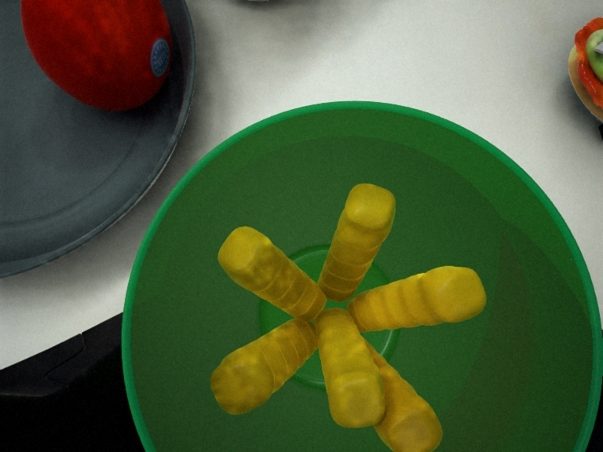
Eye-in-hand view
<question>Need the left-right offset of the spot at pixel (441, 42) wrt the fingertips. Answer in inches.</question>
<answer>3 right</answer>
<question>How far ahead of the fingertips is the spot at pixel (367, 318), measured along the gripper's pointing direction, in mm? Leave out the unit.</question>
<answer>13</answer>
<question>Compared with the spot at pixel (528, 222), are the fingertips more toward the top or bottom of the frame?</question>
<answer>bottom</answer>
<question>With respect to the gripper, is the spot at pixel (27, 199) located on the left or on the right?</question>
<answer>left</answer>
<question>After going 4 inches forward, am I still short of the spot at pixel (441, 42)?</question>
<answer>yes</answer>
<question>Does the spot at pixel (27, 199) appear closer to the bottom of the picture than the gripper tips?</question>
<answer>no</answer>
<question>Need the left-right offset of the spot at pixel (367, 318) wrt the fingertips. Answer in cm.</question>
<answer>1 right</answer>
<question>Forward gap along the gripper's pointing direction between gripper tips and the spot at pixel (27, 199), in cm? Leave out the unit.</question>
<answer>15</answer>
